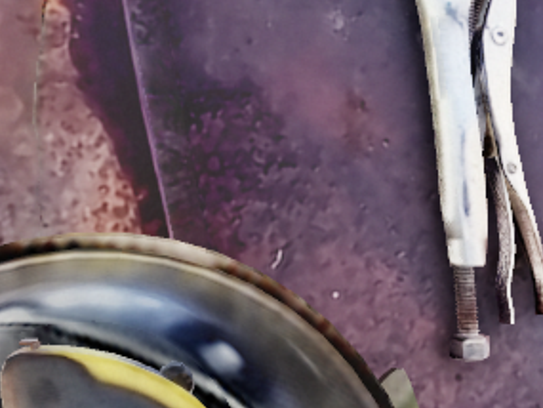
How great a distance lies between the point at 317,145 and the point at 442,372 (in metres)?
0.112

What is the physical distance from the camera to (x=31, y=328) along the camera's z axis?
24.1cm

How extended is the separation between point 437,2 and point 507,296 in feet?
0.417

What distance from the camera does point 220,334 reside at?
0.790 feet

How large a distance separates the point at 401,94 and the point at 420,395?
0.130 meters

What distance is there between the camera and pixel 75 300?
0.235 m

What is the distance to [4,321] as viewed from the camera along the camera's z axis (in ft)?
0.752

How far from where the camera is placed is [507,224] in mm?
317

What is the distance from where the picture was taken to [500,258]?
321mm

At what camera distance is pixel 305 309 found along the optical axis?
0.173 m

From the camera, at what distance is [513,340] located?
0.323 m

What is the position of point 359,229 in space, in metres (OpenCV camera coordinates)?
(0.036, 0.012, 0.306)

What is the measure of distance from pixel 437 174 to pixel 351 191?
0.041 meters

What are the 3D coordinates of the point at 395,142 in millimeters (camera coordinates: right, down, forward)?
(52, -26, 315)

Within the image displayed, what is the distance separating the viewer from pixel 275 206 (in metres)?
0.295

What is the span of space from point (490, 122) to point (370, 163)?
5.3 cm

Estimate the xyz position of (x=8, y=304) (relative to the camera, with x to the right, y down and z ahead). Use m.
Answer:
(-0.088, 0.034, 0.222)
